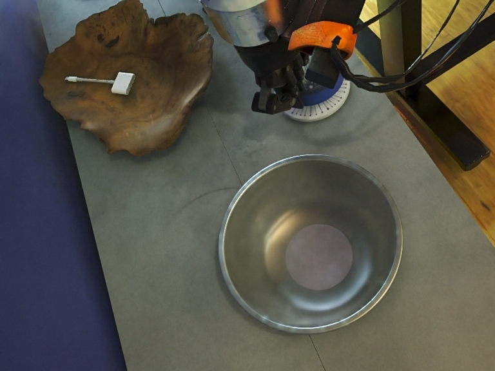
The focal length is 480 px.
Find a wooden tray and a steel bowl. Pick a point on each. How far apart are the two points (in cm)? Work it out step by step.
Wooden tray: pixel (164, 62), depth ≈ 75.3 cm
Steel bowl: pixel (274, 241), depth ≈ 59.1 cm
Difference in the image plane ≈ 30.8 cm
Depth difference = 75.3 - 59.1 = 16.2 cm
Total distance = √(difference in the image plane² + depth difference²) = √(30.8² + 16.2²) = 34.8 cm
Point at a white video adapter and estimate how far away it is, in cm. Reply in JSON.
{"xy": [122, 85], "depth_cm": 75.7}
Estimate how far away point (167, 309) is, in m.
0.61
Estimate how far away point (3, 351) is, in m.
0.42
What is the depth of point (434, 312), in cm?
51.1
